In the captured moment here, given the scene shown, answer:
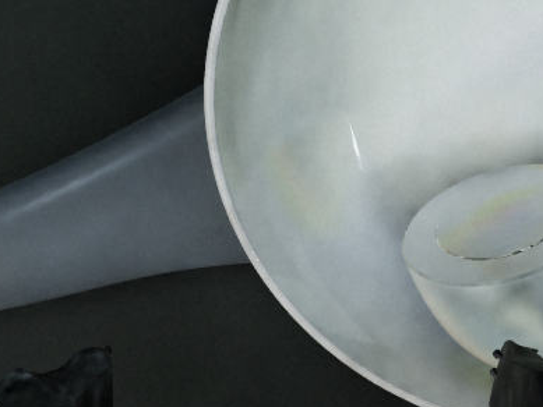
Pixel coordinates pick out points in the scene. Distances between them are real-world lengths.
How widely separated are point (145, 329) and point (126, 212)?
0.187 ft

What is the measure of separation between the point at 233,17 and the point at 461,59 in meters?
0.045

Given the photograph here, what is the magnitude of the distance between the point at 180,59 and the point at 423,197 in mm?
53

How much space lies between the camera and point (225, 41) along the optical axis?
18.5cm

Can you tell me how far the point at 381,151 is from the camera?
8.58 inches

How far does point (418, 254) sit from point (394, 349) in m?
0.022

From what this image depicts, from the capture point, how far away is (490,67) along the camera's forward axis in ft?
0.679

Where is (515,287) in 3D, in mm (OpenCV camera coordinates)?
(39, 14, 186)

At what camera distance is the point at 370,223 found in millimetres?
221

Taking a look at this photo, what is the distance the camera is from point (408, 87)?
21.1 cm

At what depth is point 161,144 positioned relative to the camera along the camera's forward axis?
0.197 meters

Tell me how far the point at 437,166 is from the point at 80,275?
0.069m

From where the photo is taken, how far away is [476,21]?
8.01 inches

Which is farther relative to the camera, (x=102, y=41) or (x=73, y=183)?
(x=102, y=41)

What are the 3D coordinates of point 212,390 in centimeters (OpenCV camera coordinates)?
(-1.3, 4.1, 25.5)

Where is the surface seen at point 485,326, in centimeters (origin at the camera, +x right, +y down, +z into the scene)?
(3.5, 2.0, 19.3)

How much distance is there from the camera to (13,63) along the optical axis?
227 millimetres

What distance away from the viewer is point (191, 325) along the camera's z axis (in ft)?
0.814

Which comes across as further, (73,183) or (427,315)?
(427,315)
